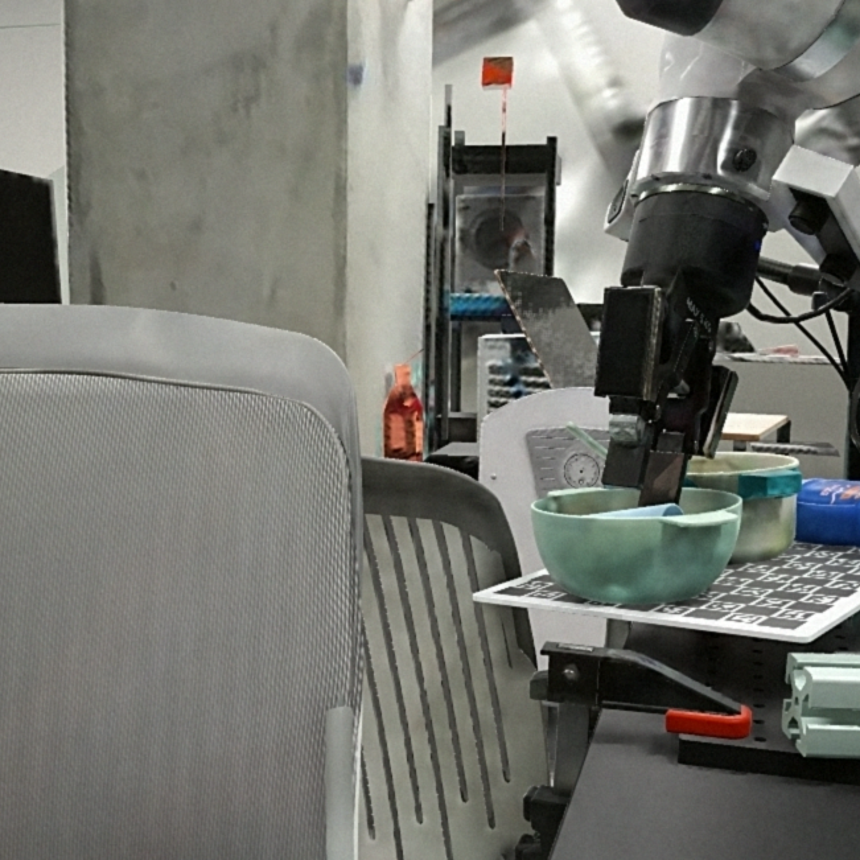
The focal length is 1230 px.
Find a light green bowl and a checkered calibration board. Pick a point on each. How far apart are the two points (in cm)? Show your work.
Light green bowl: pixel (644, 560), depth ≈ 65.2 cm
Checkered calibration board: pixel (847, 576), depth ≈ 72.2 cm
Gap across the image ≈ 13.5 cm
Depth gap = 72.2 − 65.2 = 7.0 cm
Total distance = √(gap across the image² + depth gap²) = √(13.5² + 7.0²) = 15.2 cm
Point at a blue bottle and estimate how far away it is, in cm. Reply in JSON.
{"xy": [856, 514], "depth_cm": 79.7}
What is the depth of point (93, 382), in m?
0.62
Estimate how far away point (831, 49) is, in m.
0.63
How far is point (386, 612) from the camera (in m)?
0.79
